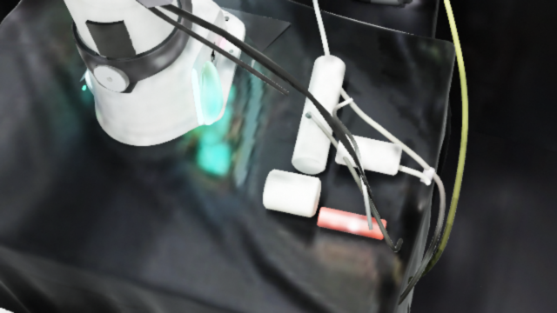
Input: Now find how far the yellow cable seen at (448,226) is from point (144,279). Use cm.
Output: 34.5 centimeters
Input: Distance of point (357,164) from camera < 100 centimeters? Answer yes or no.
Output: yes
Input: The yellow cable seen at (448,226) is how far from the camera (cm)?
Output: 81.7 centimeters
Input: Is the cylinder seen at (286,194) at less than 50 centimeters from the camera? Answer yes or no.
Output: no
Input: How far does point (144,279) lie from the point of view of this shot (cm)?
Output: 75.5 centimeters
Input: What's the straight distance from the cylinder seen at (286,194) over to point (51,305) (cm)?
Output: 42.6 centimeters
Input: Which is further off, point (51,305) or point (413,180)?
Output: point (51,305)
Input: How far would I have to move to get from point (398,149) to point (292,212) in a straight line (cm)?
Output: 13.3 centimeters
